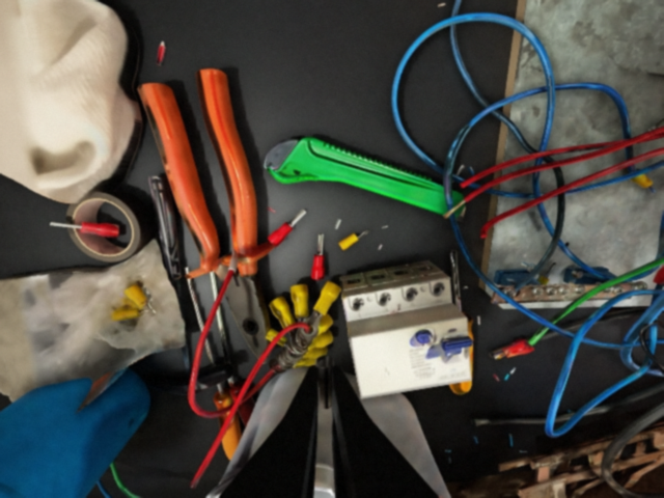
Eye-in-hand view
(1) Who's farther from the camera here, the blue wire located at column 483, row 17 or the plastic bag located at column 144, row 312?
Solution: The plastic bag
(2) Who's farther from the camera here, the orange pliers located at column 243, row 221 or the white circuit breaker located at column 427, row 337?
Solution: The orange pliers
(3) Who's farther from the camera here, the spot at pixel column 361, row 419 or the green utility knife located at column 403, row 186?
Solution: The green utility knife located at column 403, row 186
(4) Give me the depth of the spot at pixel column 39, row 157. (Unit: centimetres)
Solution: 17.5 centimetres
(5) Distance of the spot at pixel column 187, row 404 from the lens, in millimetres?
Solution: 260 millimetres
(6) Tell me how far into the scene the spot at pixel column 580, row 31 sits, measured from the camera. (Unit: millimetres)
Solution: 174 millimetres
